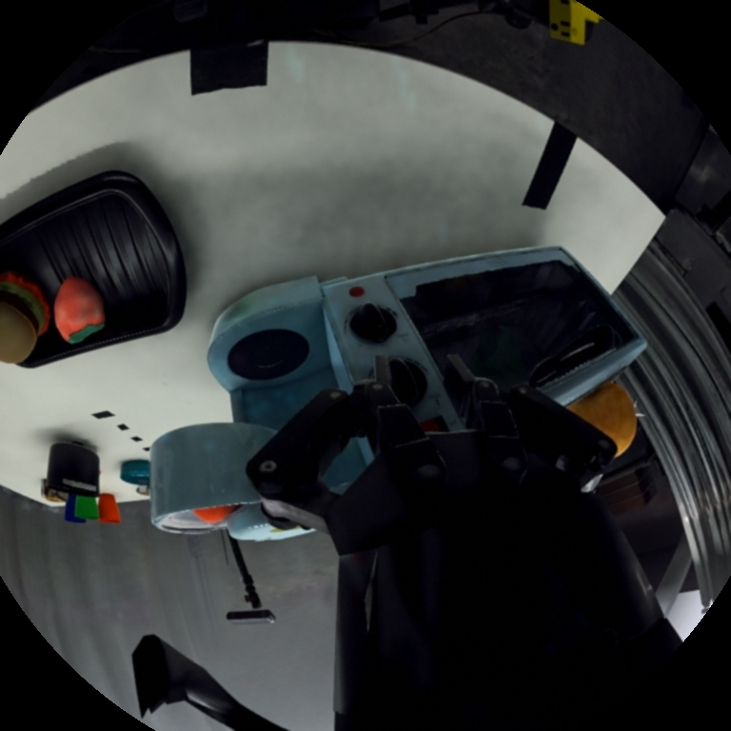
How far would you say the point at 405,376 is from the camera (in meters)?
0.18

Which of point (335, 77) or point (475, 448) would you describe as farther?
point (335, 77)

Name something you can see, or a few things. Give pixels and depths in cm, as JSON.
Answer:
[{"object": "small teal saucepan", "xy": [140, 474], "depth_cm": 49.4}, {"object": "black pot", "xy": [75, 461], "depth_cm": 28.8}, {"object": "red toy fruit", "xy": [71, 323], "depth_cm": 14.1}, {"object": "orange cup", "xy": [108, 504], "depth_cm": 51.4}]

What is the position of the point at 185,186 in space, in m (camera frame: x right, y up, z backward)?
(-0.130, 0.130, -0.153)

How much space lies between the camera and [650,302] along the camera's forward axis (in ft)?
3.53

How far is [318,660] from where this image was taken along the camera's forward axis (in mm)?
652

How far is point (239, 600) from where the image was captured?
2.446 feet

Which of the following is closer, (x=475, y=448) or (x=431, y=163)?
(x=475, y=448)

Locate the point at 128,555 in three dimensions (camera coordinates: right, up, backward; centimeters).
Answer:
(-96.0, -77.0, -71.5)

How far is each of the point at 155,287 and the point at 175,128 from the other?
13.9cm

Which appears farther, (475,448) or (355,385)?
(355,385)

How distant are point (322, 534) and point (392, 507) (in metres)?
1.08

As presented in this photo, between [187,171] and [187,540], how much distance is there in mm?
1205

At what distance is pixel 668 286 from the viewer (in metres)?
0.96

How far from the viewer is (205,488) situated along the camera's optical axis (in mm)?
136

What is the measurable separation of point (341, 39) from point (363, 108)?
0.78m

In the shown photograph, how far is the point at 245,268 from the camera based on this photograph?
0.774ft

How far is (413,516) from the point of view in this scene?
0.223 ft
